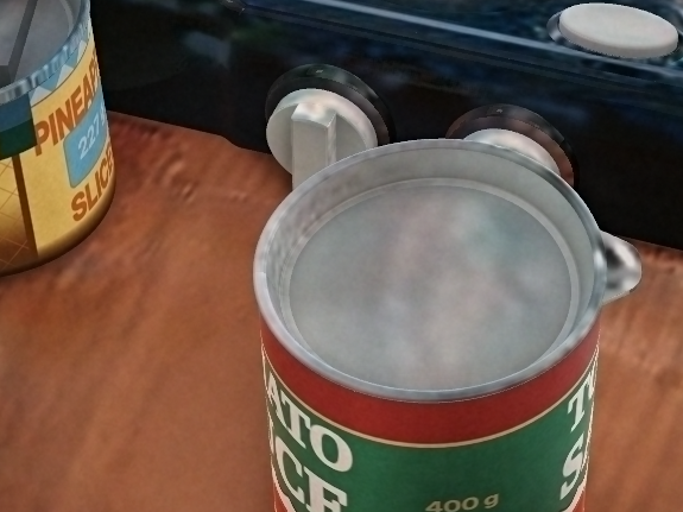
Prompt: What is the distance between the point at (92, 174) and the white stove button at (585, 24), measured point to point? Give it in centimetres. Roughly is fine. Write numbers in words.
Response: thirteen centimetres

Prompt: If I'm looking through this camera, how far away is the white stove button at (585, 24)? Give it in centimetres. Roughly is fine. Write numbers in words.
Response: forty-eight centimetres

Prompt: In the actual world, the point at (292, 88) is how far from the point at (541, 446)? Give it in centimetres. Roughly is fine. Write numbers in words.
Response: sixteen centimetres

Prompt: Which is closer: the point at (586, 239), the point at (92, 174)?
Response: the point at (586, 239)

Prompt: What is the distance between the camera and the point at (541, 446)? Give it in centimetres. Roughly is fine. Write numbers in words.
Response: thirty-six centimetres

